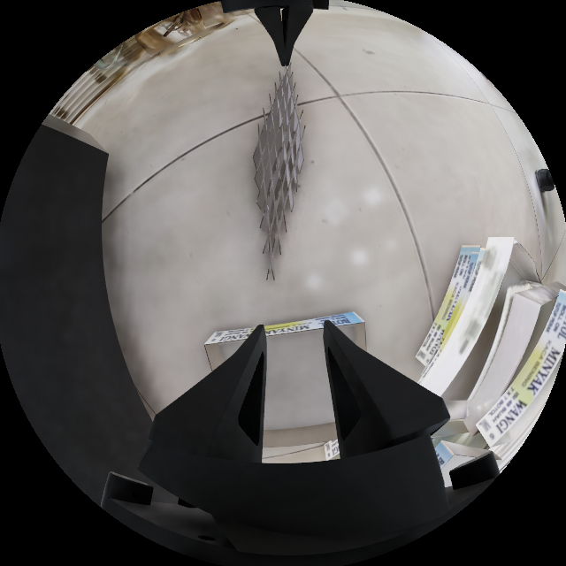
Which object has the greater depth, the grey cardboard divider grid @ [287, 98] or the spot at [74, 267]?
The grey cardboard divider grid @ [287, 98].

Need depth of the spot at [271, 325] from the camera. Report lengths in inches. Roughly is fine. Spell it out.
Seven inches.

Calculate the distance from the spot at [271, 325] to the grey cardboard divider grid @ [287, 98]. Report lengths in inches. Roughly is fine. Spell it out.
Nine inches.

Would you say the spot at [447, 381] is behind the spot at [126, 410], depth-wise, from the camera's view? (Y/N)
N.

If I'm looking through this camera, how far away is the spot at [96, 243]? Report lengths in inches. Roughly is fine. Spell it out.
Five inches.

Tell me if the spot at [96, 187] is beyond 2 inches from the camera. (Y/N)
Y.

Tell me the distance from the viewpoint to the spot at [74, 308]. Report lengths in inches. Roughly is fine. Spell it out.
Four inches.

